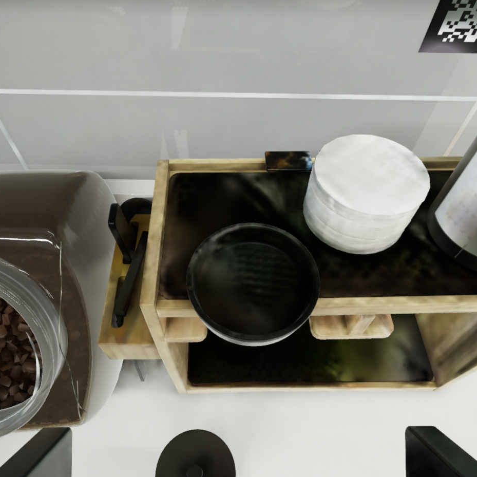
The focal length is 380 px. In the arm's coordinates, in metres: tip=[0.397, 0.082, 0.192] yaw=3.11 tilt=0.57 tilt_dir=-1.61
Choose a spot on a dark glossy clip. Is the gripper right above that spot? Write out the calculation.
Dark glossy clip: at (289, 160)
Where the gripper would land: (232, 472)
Gap right in the picture ≈ 0.039 m
Gap up in the picture ≈ 0.180 m
Picture right, in the arm's axes = (cos(yaw), sin(yaw)) = (cos(3.11), sin(3.11)) = (-1.000, 0.032)
Picture up, in the arm's axes = (-sin(yaw), cos(yaw)) = (-0.032, -1.000)
Move = gap right × picture right + gap up × picture up = 0.039 × (-1.000, 0.032) + 0.180 × (-0.032, -1.000) = (-0.045, -0.179) m
New position = tip + move = (0.397, 0.082) + (-0.045, -0.179) = (0.352, -0.097) m
Distance to move = √((-0.045)² + (-0.179)²) = 0.185 m
Lined up (within 0.02 m)? 0.185 ≥ 0.02, so no
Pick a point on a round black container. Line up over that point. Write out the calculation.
Round black container: at (267, 271)
Where the gripper would land: (232, 472)
Gap right in the picture ≈ 0.020 m
Gap up in the picture ≈ 0.095 m
Picture right, in the arm's axes = (cos(yaw), sin(yaw)) = (cos(3.11), sin(3.11)) = (-1.000, 0.032)
Picture up, in the arm's axes = (-sin(yaw), cos(yaw)) = (-0.032, -1.000)
Move = gap right × picture right + gap up × picture up = 0.020 × (-1.000, 0.032) + 0.095 × (-0.032, -1.000) = (-0.023, -0.094) m
New position = tip + move = (0.397, 0.082) + (-0.023, -0.094) = (0.374, -0.012) m
Distance to move = √((-0.023)² + (-0.094)²) = 0.097 m
Lined up to begin with (within 0.02 m)? 0.097 ≥ 0.02, so no
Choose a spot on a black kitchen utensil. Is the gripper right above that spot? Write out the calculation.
Black kitchen utensil: at (127, 286)
Where the gripper would land: (232, 472)
Gap right in the picture ≈ -0.075 m
Gap up in the picture ≈ 0.114 m
Picture right, in the arm's axes = (cos(yaw), sin(yaw)) = (cos(3.11), sin(3.11)) = (-1.000, 0.032)
Picture up, in the arm's axes = (-sin(yaw), cos(yaw)) = (-0.032, -1.000)
Move = gap right × picture right + gap up × picture up = -0.075 × (-1.000, 0.032) + 0.114 × (-0.032, -1.000) = (0.071, -0.116) m
New position = tip + move = (0.397, 0.082) + (0.071, -0.116) = (0.468, -0.034) m
Distance to move = √(0.071² + (-0.116)²) = 0.136 m
Lined up (within 0.02 m)? 0.136 ≥ 0.02, so no
